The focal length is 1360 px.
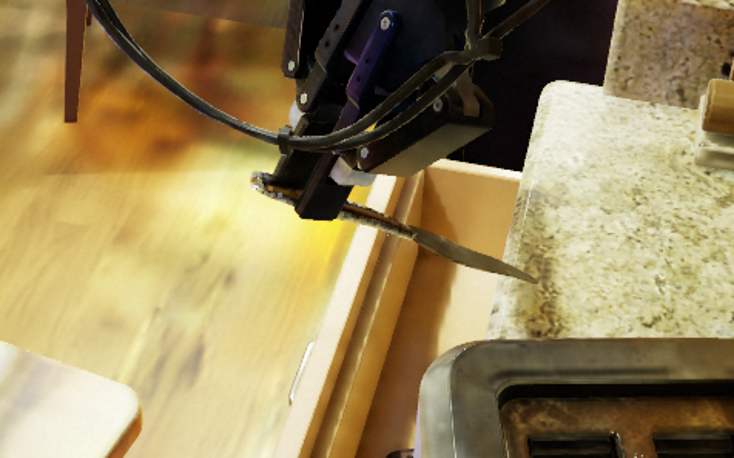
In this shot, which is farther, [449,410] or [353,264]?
[353,264]

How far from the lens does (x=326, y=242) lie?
2.351 m

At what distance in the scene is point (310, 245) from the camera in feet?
7.688

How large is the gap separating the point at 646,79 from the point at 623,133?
0.176 feet

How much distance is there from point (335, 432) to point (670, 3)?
0.423 meters

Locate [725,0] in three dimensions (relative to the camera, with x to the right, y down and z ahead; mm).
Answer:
(276, -176, 1049)

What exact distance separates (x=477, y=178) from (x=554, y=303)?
0.239m

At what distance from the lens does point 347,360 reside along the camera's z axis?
3.190 ft

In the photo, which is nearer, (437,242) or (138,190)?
(437,242)

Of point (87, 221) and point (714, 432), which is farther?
point (87, 221)

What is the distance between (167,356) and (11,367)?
48.15 inches

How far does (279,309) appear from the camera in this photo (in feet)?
7.291

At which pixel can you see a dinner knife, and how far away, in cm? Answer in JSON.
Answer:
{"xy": [367, 219], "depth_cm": 65.1}

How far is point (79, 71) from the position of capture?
98.83 inches

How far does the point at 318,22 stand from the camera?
617mm

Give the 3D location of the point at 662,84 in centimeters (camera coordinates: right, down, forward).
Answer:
(23.8, -11.7, 109.7)

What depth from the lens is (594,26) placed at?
1.127 m

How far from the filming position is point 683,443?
61.0cm
